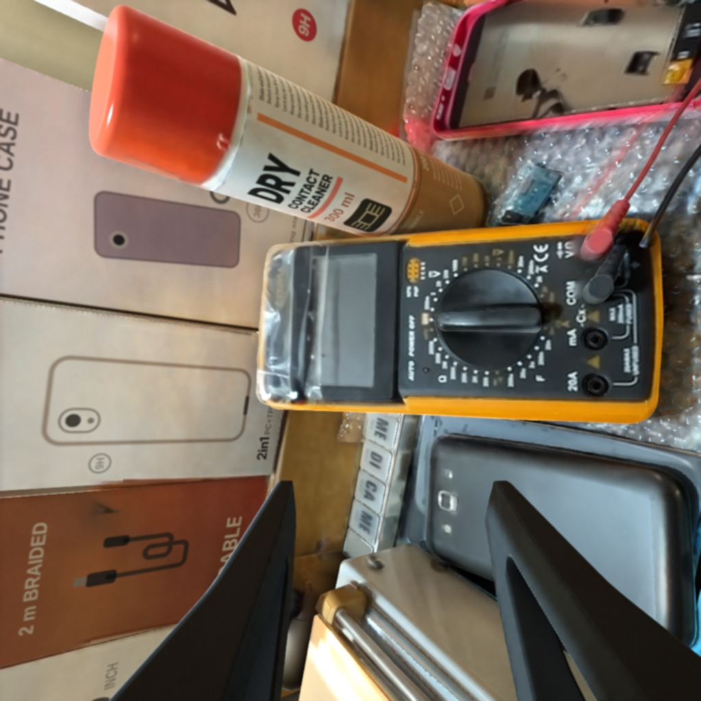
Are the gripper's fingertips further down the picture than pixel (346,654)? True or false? false
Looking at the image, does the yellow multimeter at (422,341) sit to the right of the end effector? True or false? true
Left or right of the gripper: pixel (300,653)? left
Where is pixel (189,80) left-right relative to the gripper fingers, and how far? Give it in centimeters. left: 7
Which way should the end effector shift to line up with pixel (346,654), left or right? left
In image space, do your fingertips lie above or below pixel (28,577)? above
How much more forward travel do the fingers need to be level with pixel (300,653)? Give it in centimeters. 6
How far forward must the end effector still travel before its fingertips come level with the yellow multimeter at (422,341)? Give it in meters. 0.11
